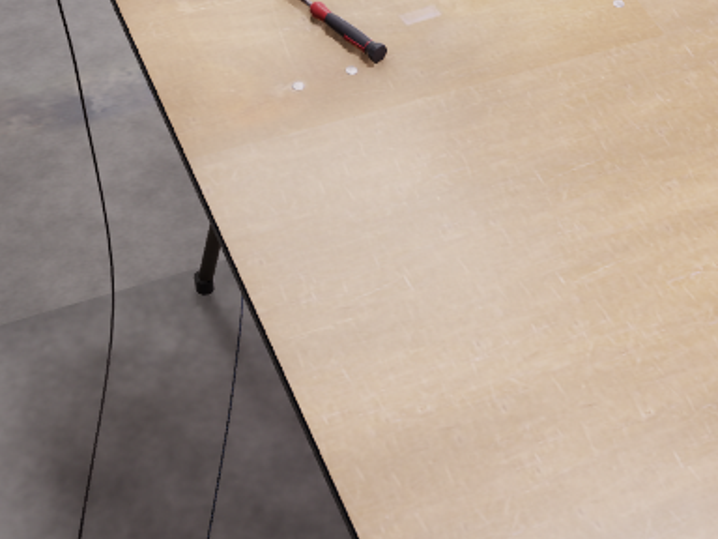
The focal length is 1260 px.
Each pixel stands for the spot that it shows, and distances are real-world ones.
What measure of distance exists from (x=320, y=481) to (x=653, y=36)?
85.2cm

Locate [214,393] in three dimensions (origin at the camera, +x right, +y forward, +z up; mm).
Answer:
(-226, 2016, -197)

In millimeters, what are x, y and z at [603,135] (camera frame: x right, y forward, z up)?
(260, 1339, 142)

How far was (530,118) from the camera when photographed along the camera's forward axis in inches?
53.30

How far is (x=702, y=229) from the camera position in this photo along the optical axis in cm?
125.6

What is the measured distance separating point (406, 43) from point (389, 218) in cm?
26.0

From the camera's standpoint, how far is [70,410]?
6.549 feet

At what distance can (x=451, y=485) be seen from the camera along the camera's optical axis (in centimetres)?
106.9

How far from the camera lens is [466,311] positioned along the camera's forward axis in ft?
3.90

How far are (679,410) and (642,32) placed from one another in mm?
518

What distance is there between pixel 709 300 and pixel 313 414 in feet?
1.31

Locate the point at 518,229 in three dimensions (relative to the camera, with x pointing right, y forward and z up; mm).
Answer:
(160, 1254, 40)

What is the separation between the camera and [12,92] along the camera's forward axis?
2.44m

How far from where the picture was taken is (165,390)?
2.02m

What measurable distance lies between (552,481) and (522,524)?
0.05 m

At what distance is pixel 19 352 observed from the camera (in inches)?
81.33

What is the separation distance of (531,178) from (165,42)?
434 millimetres

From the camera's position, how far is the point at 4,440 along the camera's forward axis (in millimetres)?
1962
